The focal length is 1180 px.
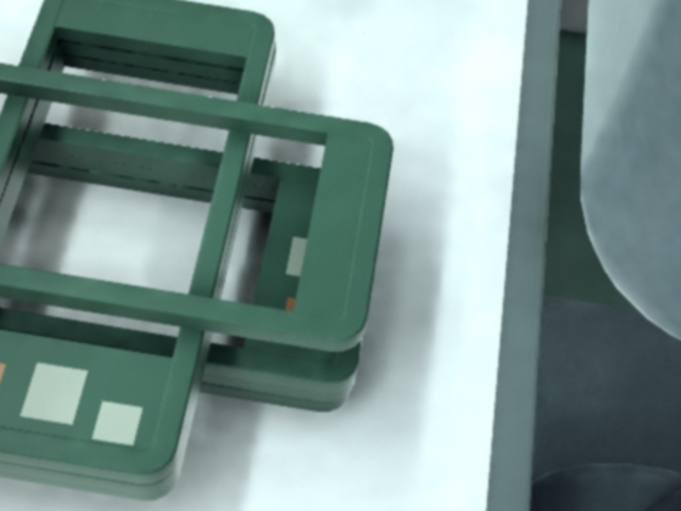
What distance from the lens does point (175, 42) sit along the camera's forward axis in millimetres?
384

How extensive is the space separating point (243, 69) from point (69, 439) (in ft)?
0.462

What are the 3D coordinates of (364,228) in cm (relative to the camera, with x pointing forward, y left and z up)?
(34.3, -0.7, 0.8)

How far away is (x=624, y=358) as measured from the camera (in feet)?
3.038

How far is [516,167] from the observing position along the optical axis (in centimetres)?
42.4

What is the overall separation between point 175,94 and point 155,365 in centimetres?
8.9

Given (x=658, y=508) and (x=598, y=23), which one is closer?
(x=598, y=23)

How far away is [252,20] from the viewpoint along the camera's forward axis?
39.1cm

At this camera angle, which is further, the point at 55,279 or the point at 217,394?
the point at 217,394

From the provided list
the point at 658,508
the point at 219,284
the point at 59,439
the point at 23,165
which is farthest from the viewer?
the point at 658,508

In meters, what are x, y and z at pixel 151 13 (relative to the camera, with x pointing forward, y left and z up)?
(0.390, 0.062, 0.080)

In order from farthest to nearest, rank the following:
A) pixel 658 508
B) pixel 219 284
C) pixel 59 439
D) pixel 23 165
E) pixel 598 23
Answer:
pixel 658 508
pixel 23 165
pixel 219 284
pixel 59 439
pixel 598 23

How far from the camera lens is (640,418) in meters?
0.896

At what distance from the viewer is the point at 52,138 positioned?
38.7cm

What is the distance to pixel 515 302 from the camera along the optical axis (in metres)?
0.394

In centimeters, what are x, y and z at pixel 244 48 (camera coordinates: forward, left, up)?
(38.5, 3.1, 6.8)

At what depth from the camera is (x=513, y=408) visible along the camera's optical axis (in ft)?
1.227

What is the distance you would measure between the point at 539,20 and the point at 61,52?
0.185m

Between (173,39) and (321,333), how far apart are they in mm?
120

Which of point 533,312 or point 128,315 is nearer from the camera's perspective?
point 128,315

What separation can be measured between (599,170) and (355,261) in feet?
0.347

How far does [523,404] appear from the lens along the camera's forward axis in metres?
0.375

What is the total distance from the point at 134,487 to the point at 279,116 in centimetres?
12.0
